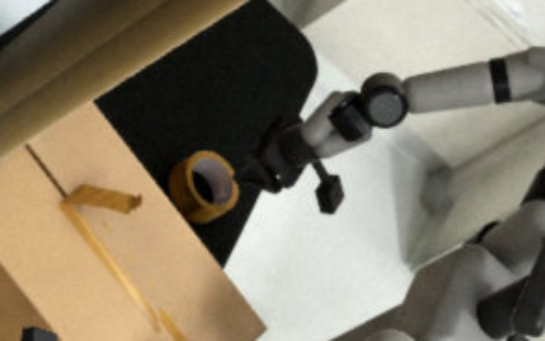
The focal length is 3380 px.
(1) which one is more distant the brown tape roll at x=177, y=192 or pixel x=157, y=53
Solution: The brown tape roll at x=177, y=192.
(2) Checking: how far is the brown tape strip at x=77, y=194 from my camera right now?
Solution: 444 centimeters.
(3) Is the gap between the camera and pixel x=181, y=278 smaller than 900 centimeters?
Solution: Yes.
